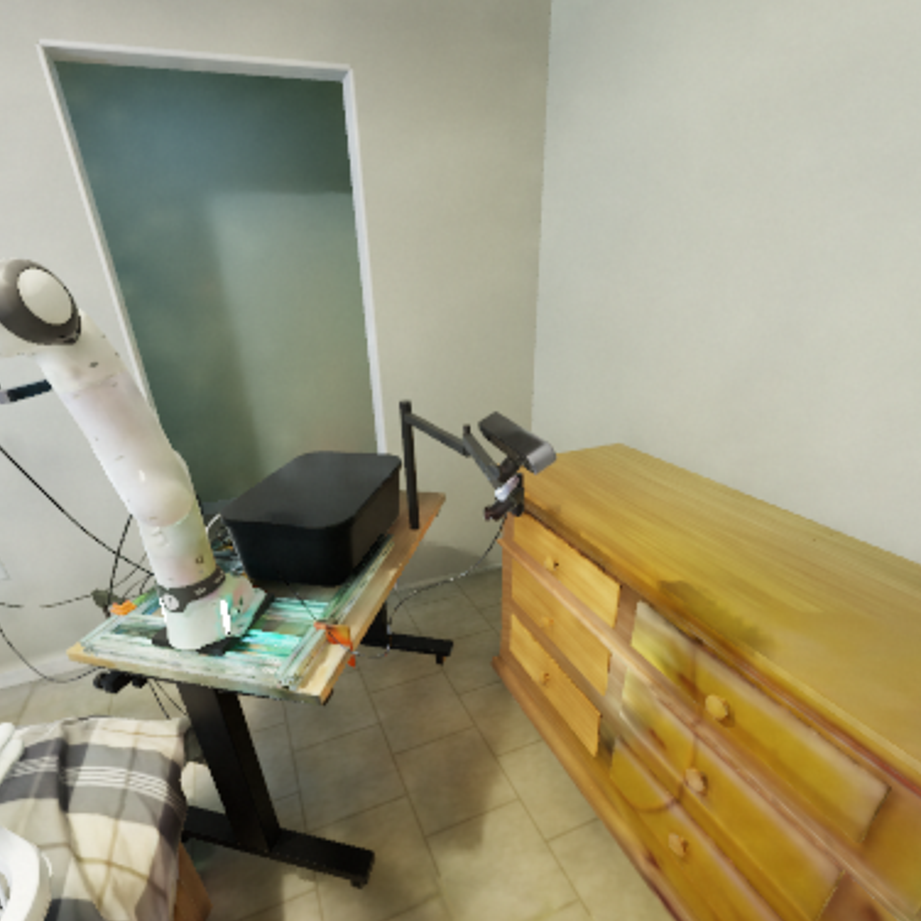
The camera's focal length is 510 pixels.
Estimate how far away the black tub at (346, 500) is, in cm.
141.6
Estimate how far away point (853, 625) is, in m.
0.88
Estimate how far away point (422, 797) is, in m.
1.58
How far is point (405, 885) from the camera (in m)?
1.35
